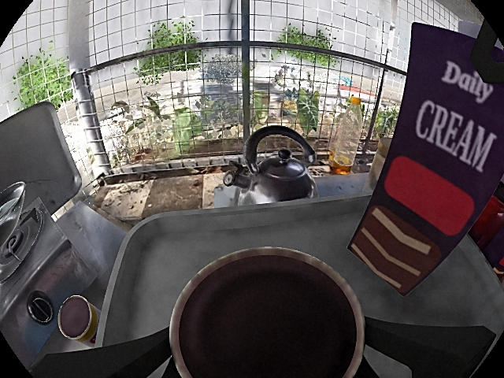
Can you tell me the distance from the gripper's fingers to the steel kettle located at (262, 189)? about 295 millimetres
